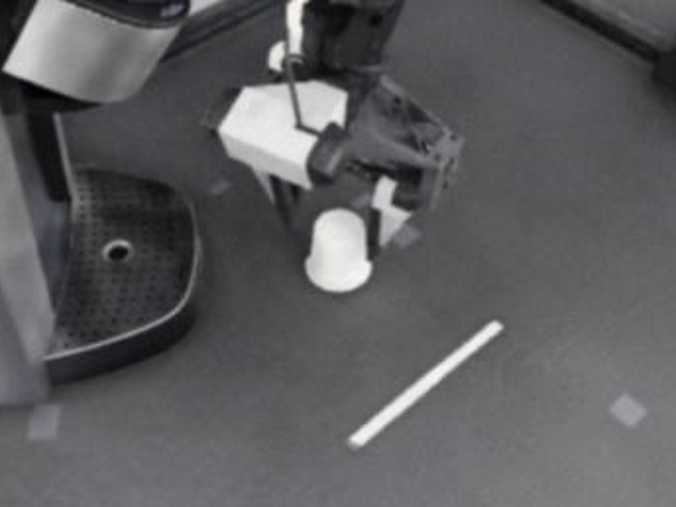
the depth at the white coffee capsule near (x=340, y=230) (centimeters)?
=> It's about 71.0 cm away.
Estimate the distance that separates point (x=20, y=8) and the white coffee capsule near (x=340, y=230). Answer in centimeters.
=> The distance is about 28.6 cm.
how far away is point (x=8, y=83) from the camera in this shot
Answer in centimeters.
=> Around 53.6 cm.
